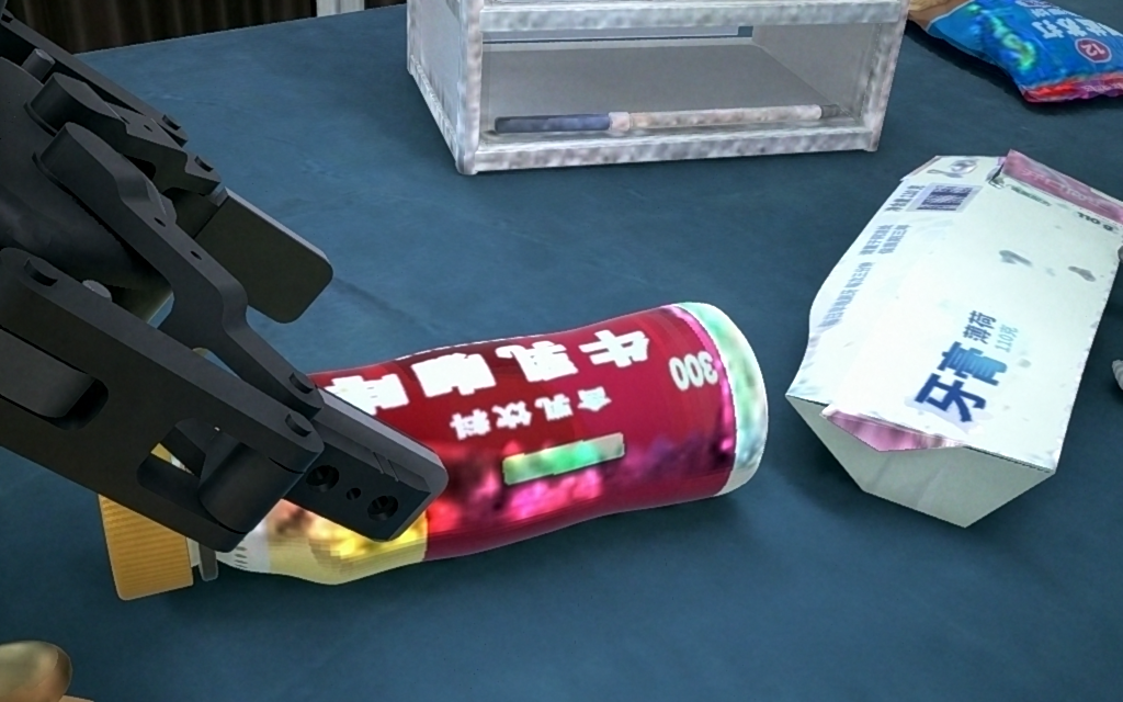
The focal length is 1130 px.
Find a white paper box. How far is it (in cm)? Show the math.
Position in the image: (1000, 278)
Edge pixels: (821, 287), (1084, 367)
Apparent size = √((1084 - 821)² + (367 - 287)²) = 275 px
Physical size ≈ 8.7 cm
Depth = focal length · physical size / apparent size = 1130 · 8.7 / 275 = 35.7 cm
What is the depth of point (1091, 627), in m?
0.296
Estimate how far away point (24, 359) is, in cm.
16.4
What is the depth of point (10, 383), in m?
0.165
